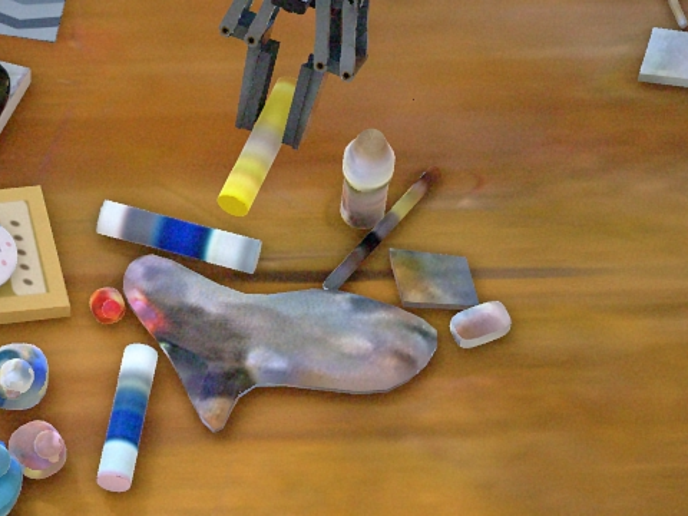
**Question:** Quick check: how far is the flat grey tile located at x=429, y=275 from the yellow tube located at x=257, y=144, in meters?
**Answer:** About 0.16 metres.

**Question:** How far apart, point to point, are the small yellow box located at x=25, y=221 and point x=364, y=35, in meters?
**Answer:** About 0.27 metres.

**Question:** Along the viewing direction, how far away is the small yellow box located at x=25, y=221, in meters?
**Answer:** About 2.34 metres.

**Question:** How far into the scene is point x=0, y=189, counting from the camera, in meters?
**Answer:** About 2.35 metres.

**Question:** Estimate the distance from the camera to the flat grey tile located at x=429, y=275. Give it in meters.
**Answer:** About 2.35 metres.

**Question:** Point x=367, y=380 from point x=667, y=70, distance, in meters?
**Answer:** About 0.34 metres.

